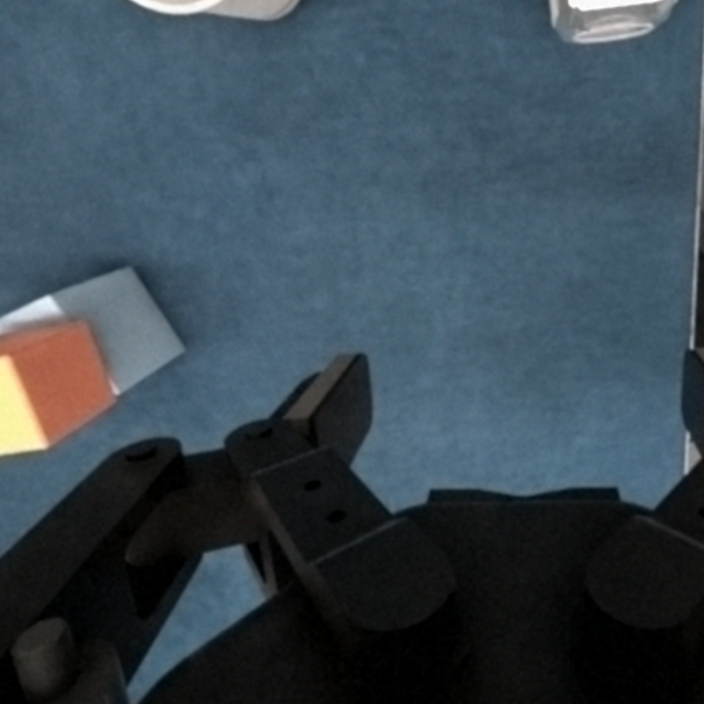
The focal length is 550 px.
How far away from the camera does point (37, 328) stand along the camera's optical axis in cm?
37.1

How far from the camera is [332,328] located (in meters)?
0.397

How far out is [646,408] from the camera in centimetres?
34.9

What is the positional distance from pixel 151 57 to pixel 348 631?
14.91 inches

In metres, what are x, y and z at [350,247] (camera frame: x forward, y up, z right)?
(0.369, 0.074, 0.009)

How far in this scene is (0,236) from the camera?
0.440 metres

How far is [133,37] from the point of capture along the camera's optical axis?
0.358 metres

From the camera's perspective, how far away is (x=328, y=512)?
0.273 ft

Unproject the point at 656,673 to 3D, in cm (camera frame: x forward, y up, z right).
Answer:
(5.3, -3.2, 3.2)

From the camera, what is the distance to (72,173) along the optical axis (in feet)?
1.332

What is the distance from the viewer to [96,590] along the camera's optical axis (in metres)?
0.097

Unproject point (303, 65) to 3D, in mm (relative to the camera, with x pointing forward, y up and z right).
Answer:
(332, 177, -21)

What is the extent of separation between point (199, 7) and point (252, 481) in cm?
23.8

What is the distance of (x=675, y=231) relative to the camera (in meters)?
0.296
